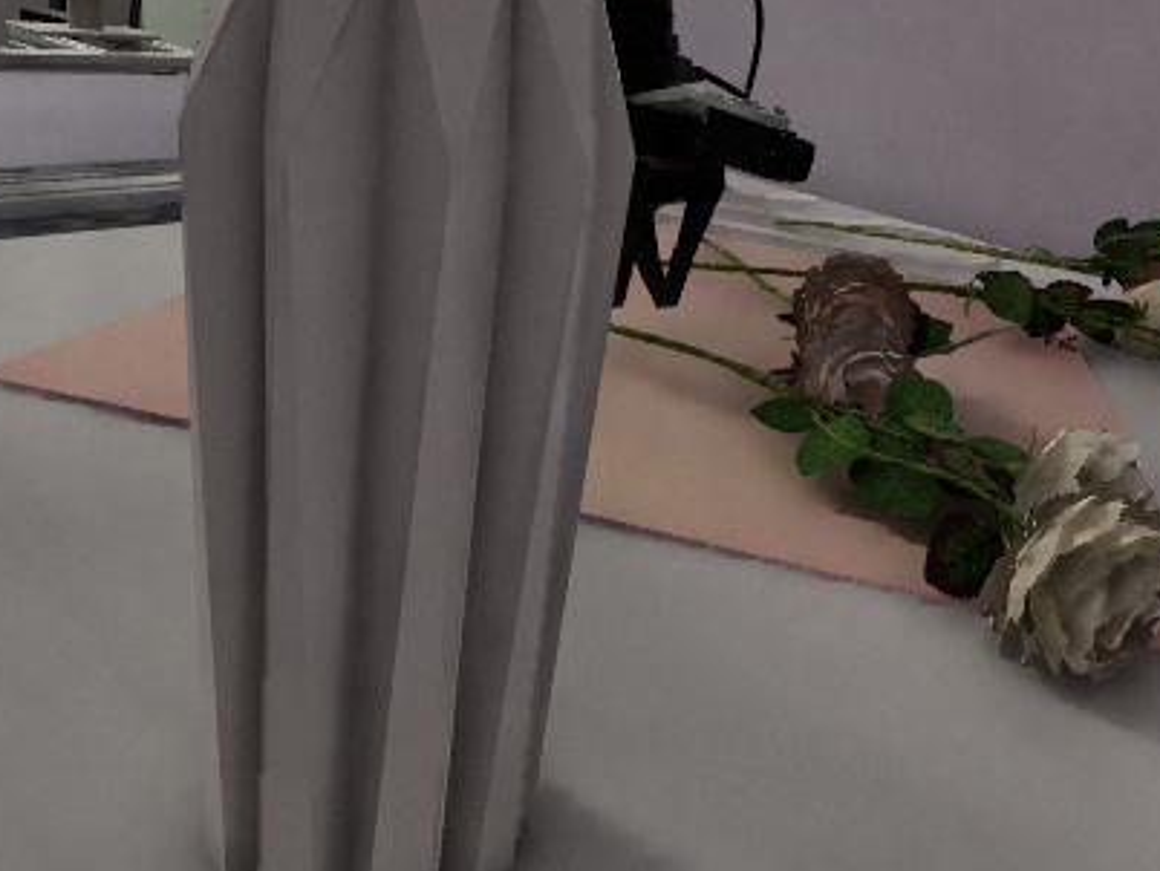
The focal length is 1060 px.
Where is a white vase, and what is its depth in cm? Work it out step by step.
Location: (350, 330)
Edges: (184, 269), (614, 290)
Span in pixels = sqrt((614 - 184)^2 + (290 - 269)^2) = 431 px
Physical span ≈ 7.8 cm
Depth = focal length * physical span / span in pixels = 1060 * 7.8 / 431 = 19.2 cm
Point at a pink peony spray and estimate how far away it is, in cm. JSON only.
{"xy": [1141, 243], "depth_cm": 87.5}
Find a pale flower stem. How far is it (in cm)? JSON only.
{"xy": [849, 353], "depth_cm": 52.6}
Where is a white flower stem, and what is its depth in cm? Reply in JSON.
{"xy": [1054, 598], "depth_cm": 35.1}
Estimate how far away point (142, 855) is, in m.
0.24
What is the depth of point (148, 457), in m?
0.41
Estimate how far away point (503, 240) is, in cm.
18.4
